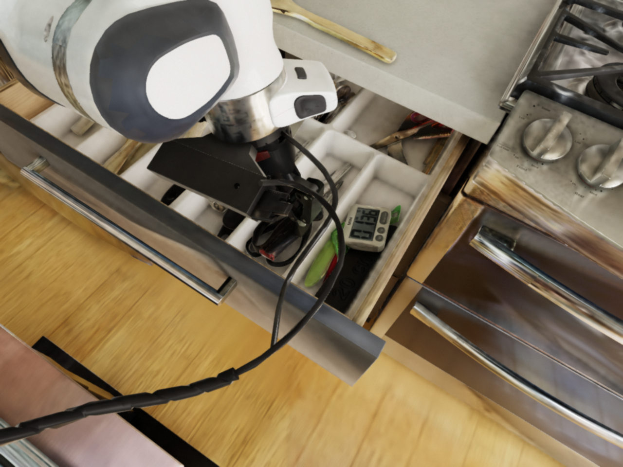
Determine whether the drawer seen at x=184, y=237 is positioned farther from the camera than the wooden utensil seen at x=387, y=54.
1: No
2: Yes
1

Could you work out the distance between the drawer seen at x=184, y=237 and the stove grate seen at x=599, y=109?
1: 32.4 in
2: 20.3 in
2

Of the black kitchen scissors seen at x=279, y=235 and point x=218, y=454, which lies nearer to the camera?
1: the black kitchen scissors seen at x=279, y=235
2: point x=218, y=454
1

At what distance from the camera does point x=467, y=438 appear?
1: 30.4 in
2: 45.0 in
2

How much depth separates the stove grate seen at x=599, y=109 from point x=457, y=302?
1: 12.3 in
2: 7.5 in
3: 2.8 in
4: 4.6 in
1

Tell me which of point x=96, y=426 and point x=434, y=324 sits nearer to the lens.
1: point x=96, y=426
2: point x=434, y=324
1

